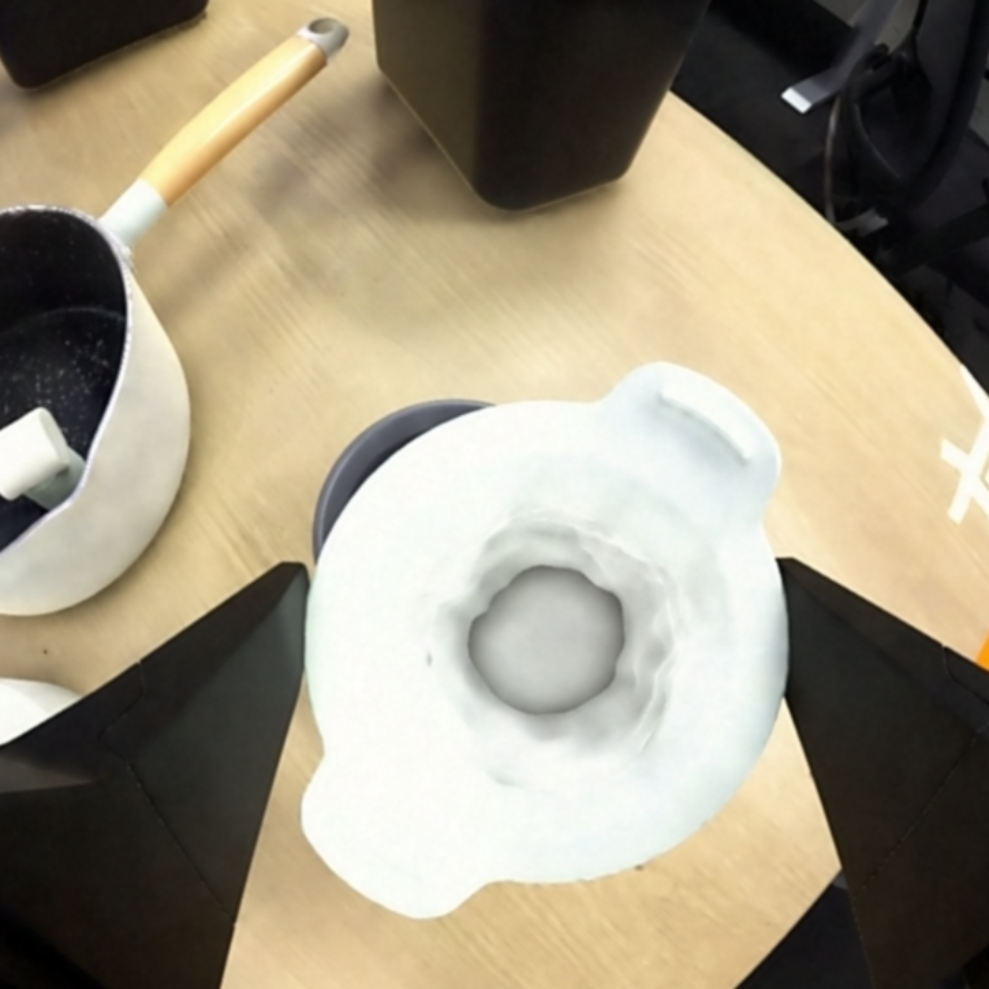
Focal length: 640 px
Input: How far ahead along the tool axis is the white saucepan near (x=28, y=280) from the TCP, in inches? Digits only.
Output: 7.1
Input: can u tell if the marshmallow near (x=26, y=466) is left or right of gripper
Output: left
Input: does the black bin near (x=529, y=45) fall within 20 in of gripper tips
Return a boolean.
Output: true
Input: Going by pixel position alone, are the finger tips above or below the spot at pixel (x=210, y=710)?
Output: above
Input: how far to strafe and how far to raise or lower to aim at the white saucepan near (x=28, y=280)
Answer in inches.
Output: left: 9.2, up: 1.4
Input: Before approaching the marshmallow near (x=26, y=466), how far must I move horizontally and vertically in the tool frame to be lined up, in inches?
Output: left: 7.2, down: 1.0
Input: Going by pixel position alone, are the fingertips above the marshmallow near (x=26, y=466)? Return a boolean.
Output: false
